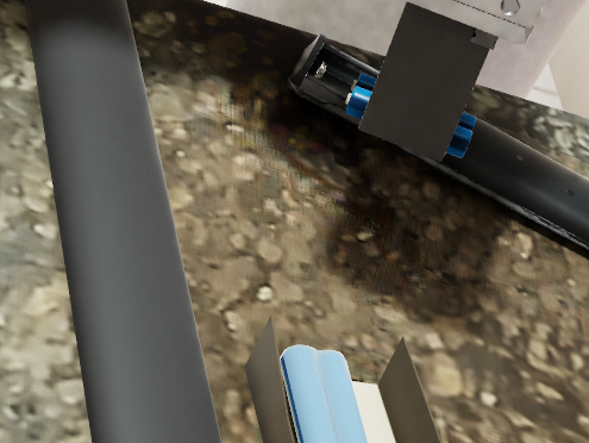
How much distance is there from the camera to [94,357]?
0.490 meters

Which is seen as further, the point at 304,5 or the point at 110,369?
the point at 304,5

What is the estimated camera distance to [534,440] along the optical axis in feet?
1.812

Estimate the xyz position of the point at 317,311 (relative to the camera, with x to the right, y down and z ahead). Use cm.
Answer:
(0.7, 2.8, 55.5)

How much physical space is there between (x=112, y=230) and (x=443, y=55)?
0.127 m

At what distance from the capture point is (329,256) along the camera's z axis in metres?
0.578

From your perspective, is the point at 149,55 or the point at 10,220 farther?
the point at 149,55

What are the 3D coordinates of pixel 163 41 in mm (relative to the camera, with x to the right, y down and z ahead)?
(-47, -64, 632)

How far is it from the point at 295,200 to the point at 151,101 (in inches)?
2.36

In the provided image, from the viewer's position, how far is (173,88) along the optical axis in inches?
24.11

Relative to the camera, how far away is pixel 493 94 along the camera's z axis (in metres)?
0.702

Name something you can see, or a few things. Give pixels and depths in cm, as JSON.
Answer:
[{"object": "black remote back cover", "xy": [124, 193], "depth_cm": 54.0}]

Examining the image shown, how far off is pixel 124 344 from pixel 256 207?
102 mm

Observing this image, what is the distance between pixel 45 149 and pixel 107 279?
6.5 centimetres

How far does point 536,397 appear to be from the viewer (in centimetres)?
56.9

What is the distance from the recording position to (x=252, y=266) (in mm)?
558

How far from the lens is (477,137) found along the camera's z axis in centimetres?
64.4
